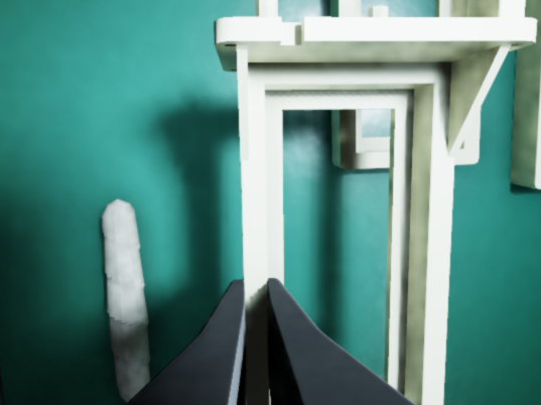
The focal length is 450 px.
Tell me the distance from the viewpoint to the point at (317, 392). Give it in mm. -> roughly 61 millimeters
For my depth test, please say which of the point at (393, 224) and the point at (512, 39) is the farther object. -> the point at (393, 224)
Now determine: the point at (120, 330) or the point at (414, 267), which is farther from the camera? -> the point at (120, 330)
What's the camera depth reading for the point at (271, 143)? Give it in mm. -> roughly 118 millimeters
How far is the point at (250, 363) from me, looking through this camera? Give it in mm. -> roughly 113 millimeters
